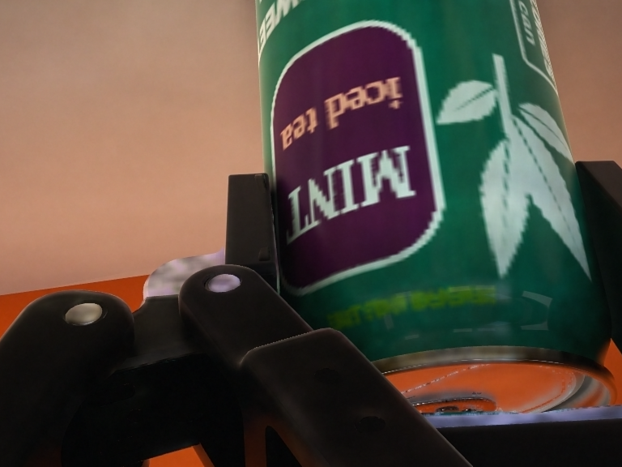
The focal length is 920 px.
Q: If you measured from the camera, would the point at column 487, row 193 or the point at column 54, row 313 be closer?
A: the point at column 54, row 313
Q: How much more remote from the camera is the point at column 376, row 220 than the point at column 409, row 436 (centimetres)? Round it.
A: 5 cm
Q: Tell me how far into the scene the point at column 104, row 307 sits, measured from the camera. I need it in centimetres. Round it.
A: 12 cm
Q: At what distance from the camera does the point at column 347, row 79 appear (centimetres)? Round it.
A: 15 cm
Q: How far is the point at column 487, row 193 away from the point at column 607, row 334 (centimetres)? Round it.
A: 3 cm
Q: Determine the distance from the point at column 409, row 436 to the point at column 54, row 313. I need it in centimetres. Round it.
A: 5 cm
